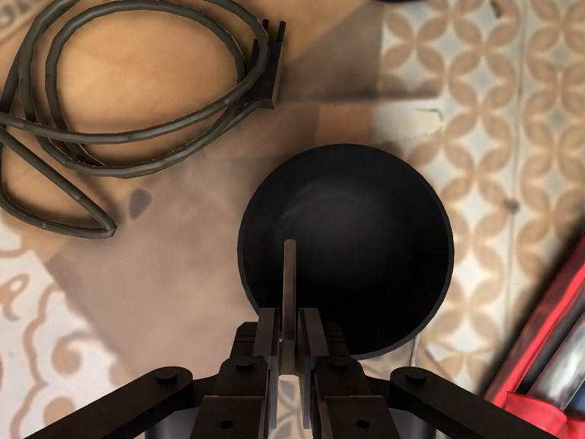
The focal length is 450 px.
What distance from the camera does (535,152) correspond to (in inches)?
10.00

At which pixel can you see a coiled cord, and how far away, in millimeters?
[257, 91], 245 millimeters

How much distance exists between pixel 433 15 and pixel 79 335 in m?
0.275

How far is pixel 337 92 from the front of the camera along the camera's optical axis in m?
0.259

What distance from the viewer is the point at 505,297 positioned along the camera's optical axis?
0.248 m

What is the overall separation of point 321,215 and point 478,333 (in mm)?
109

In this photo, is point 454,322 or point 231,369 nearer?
point 231,369

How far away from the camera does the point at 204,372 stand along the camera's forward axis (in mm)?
248

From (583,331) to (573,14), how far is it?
18.1 cm

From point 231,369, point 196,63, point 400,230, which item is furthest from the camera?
point 196,63

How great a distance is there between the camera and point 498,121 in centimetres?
25.6

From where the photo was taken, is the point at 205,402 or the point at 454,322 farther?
the point at 454,322

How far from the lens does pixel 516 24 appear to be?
0.854ft

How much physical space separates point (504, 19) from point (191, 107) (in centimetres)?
19.0

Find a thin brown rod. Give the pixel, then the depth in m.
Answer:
(284,373), 0.152 m

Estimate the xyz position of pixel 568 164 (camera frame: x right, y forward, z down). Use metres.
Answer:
(0.157, 0.253, -0.031)

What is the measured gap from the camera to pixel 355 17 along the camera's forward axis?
26.3cm

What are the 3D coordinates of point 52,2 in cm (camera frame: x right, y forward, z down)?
(-13.7, 25.4, -12.4)

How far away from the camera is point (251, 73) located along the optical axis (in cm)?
24.3
